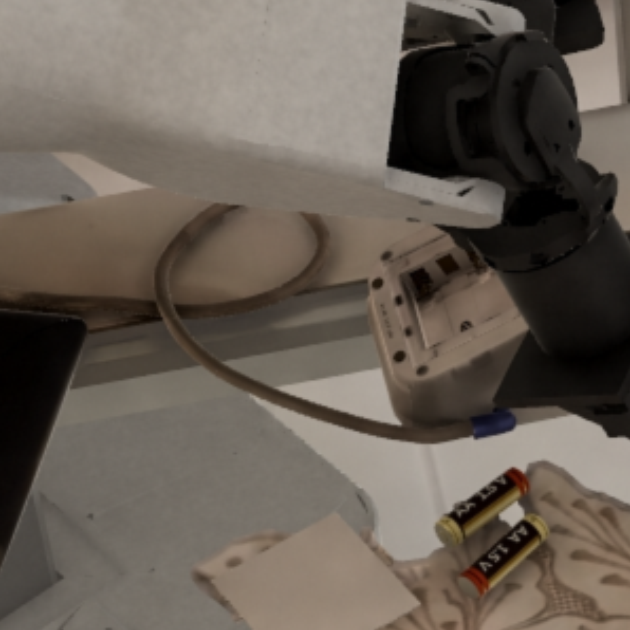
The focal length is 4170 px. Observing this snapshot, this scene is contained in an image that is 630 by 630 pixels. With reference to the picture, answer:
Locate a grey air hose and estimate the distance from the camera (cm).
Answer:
(261, 390), 200.5 cm

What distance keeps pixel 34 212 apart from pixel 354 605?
32.6 cm

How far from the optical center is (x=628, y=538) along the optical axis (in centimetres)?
191.9

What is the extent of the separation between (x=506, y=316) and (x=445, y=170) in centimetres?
21.1

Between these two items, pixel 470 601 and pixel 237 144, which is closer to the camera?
pixel 237 144

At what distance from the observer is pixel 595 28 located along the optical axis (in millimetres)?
2039

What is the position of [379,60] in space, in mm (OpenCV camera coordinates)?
(27, -105, 1731)

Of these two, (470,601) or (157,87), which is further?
(470,601)

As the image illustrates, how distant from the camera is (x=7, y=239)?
2105 millimetres

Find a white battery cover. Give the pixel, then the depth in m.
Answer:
[335, 607], 1.903 m

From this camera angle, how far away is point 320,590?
6.269ft

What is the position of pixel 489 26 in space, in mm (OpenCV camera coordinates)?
(74, -122, 1765)

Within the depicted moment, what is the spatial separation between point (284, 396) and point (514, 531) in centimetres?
15.1

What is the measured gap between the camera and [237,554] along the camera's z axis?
1935 mm

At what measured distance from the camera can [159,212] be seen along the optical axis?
2.109 metres

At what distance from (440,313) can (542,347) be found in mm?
176

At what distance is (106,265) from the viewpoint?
2085mm

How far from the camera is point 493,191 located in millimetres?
1753
